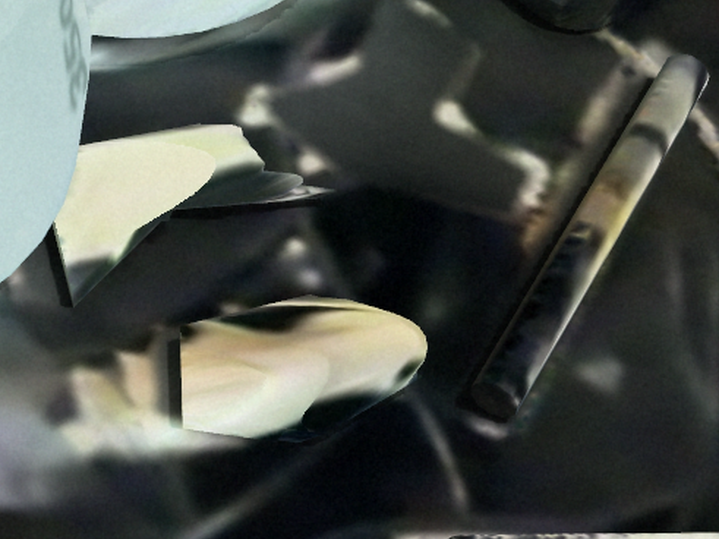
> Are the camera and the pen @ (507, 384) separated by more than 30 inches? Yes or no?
No
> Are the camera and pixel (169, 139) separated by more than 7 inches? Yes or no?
Yes
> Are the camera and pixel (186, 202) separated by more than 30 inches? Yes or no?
No
